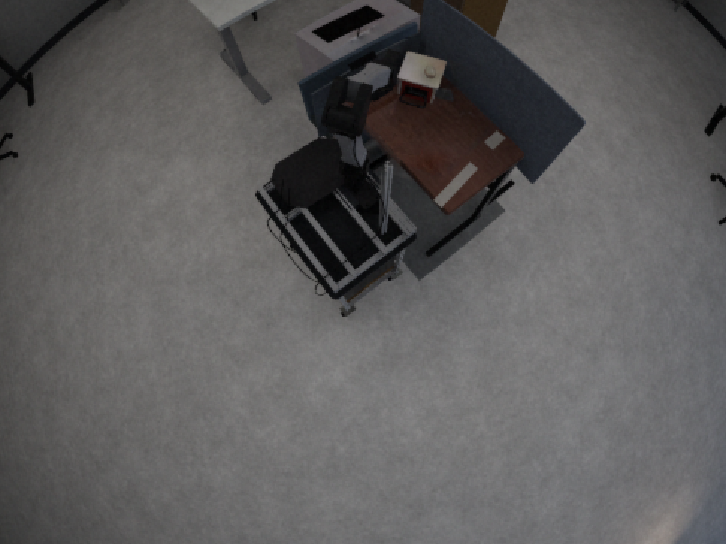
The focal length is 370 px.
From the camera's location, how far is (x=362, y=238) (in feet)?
3.829

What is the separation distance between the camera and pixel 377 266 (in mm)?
1146

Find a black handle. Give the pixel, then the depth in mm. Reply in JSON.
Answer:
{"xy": [413, 88], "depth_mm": 1175}

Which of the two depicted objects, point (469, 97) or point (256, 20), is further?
point (256, 20)

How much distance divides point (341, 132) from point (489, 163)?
0.582m

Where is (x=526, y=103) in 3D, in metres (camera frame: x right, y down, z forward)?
(0.522, -0.537, 1.008)

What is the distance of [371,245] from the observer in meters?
1.161

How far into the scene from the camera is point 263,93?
1.986m

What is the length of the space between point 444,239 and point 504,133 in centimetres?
67.4

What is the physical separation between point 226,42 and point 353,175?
140.6cm

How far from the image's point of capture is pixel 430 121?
1.205 metres

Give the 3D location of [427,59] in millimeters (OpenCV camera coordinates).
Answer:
(234, -765, 1154)

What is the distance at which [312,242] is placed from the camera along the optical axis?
3.834ft

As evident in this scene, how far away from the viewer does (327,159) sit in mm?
1177

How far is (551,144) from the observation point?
1032mm

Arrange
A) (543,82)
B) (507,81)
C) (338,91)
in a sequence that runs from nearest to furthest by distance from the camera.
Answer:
(338,91)
(543,82)
(507,81)

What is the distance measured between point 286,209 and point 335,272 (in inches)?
10.82

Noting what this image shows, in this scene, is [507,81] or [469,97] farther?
[469,97]
